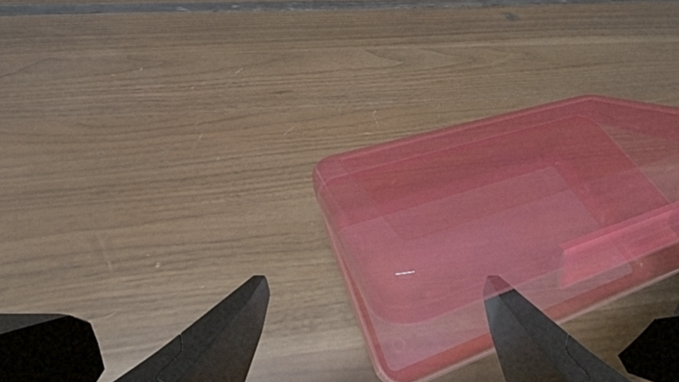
The point at column 169, row 212 lies ahead of the gripper tips, along the gripper axis, by 10.3 centimetres.
Compared with the fingertips, the point at column 56, row 238 sits off to the side by 20.8 centimetres left.
To line up with the point at column 169, row 212, the gripper must shift left.
